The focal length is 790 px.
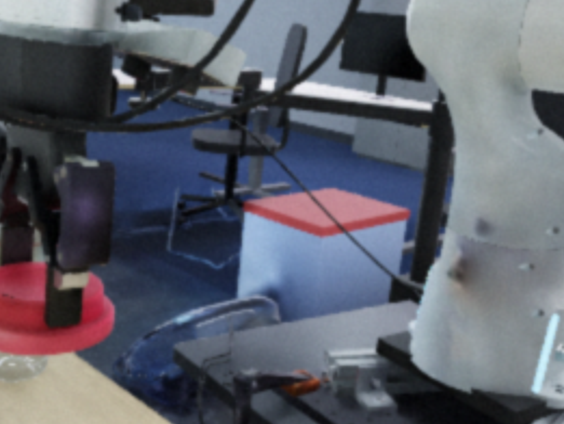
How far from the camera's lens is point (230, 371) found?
881mm

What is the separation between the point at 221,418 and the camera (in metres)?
2.314

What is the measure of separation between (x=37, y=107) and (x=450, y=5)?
424 millimetres

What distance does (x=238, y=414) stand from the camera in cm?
78.3

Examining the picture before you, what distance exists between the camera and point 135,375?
235.3cm

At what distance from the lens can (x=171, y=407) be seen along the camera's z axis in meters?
2.339

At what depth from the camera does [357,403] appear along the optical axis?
82.0 cm

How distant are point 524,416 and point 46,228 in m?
0.478

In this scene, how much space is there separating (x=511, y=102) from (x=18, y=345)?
1.598ft

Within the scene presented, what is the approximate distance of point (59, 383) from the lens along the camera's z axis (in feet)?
2.354

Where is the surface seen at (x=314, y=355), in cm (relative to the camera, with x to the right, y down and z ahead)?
(3.7, 17.2, 95.2)

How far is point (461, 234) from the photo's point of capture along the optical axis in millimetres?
748

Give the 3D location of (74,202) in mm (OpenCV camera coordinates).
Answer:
(-112, -5, 416)

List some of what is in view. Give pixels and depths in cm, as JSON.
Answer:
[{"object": "red cup lid", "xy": [5, 299], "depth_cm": 46.0}]
